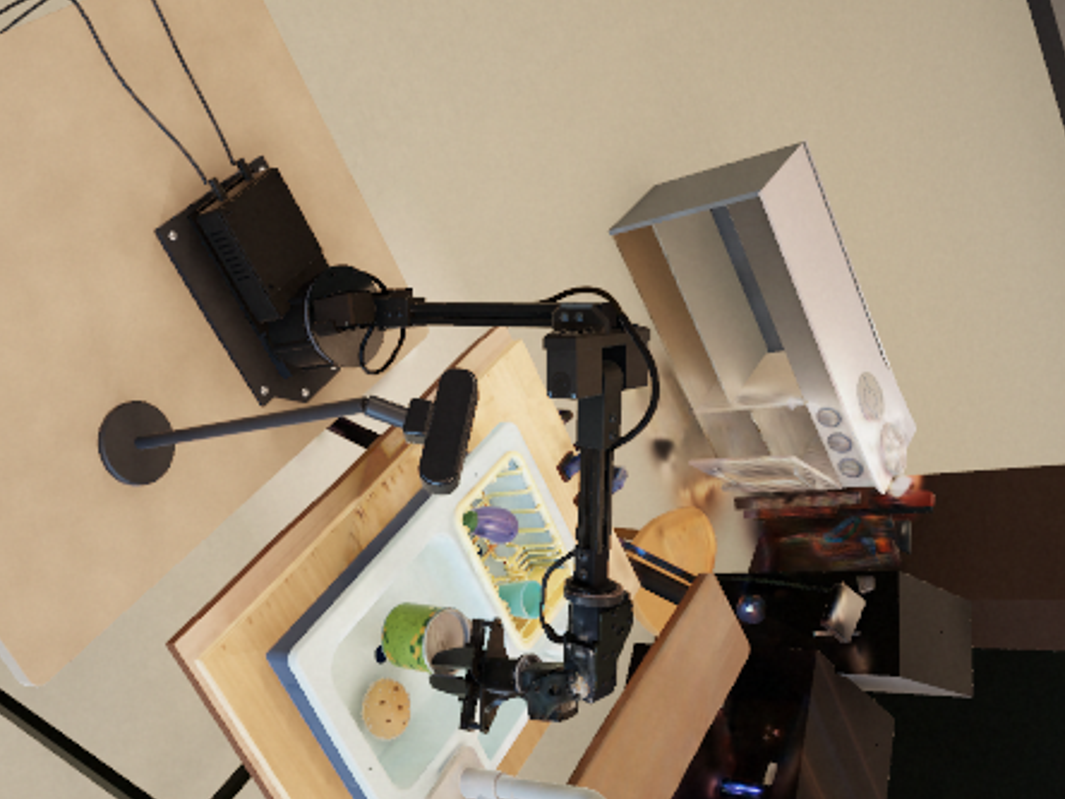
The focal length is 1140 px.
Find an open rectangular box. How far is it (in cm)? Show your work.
Pixel: (759, 214)
Edges: (707, 169), (817, 489)
Size in pixels = sqrt((817 - 707)^2 + (489 - 169)^2) = 338 px
Physical size ≈ 85.4 cm
Depth = focal length * physical size / size in pixels = 1140 * 85.4 / 338 = 288.0 cm
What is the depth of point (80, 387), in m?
0.986
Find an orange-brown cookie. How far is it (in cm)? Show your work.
Pixel: (382, 706)
Edges: (386, 676), (386, 738)
Size in pixels = 738 - 676 = 62 px
Physical size ≈ 5.8 cm
Depth = focal length * physical size / size in pixels = 1140 * 5.8 / 62 = 106.6 cm
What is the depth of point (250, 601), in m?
1.078
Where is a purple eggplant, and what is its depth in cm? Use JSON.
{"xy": [492, 526], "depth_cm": 120.7}
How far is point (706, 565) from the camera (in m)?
2.202
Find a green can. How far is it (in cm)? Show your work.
Pixel: (404, 637)
Edges: (403, 669), (413, 602)
Size in pixels = sqrt((413 - 403)^2 + (669 - 602)^2) = 68 px
Physical size ≈ 6.4 cm
Depth = focal length * physical size / size in pixels = 1140 * 6.4 / 68 = 107.3 cm
